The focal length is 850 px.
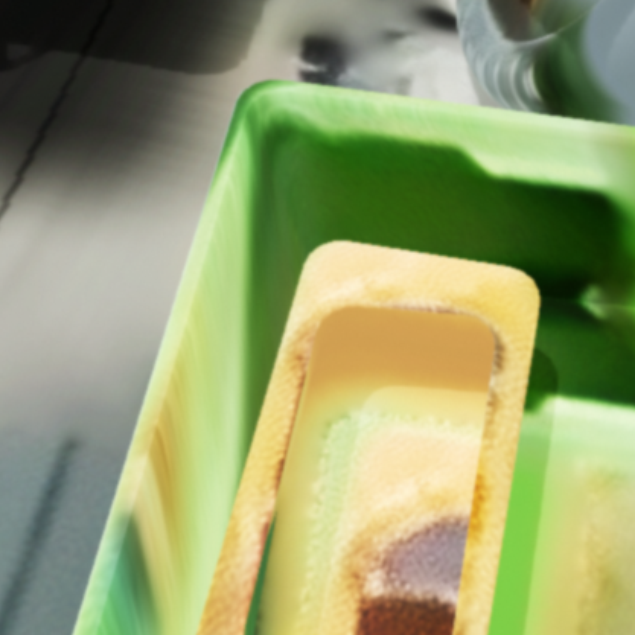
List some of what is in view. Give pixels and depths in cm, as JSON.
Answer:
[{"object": "orange open container", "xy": [416, 443], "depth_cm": 37.5}]

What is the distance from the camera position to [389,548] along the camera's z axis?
35.1cm

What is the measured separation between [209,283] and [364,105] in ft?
0.337

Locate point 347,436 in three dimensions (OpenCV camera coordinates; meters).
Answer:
(0.014, 0.053, 0.379)

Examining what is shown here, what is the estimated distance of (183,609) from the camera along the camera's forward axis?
0.281m

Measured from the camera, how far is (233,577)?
284 millimetres

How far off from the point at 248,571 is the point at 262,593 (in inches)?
2.57

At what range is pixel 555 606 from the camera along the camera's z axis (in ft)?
1.104

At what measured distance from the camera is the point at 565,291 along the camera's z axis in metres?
0.411

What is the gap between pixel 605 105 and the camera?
1.162ft

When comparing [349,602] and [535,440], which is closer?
[349,602]

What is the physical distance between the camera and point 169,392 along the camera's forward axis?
0.277 metres

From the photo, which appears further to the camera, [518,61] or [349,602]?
[518,61]

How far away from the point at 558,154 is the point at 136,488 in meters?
0.211

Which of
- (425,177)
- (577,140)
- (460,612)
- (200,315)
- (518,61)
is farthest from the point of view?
(518,61)

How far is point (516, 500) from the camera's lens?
1.184 ft

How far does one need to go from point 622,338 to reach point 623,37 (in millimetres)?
149

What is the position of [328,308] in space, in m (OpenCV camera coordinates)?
(0.005, -0.004, 0.338)
